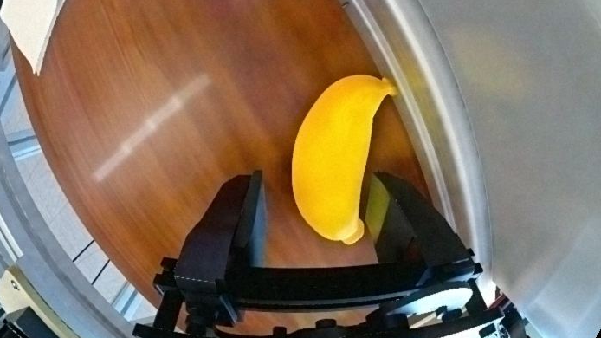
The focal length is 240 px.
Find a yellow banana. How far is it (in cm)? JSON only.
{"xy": [338, 167], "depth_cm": 8.4}
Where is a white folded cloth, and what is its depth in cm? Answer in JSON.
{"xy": [35, 63], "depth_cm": 8.5}
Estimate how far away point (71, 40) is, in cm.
8.8
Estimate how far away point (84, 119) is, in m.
0.100
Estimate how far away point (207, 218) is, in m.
0.067
